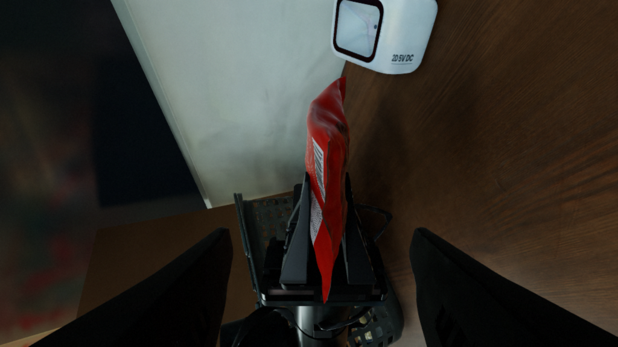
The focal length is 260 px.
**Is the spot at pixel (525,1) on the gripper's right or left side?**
right

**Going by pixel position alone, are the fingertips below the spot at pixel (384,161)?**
yes

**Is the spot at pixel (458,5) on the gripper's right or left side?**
right

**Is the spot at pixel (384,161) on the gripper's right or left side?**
right

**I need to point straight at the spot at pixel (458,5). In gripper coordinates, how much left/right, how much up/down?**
0.159 m right, then 0.089 m up

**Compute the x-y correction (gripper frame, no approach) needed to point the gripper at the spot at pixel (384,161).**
0.132 m right, then 0.154 m down

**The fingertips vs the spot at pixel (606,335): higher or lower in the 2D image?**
higher

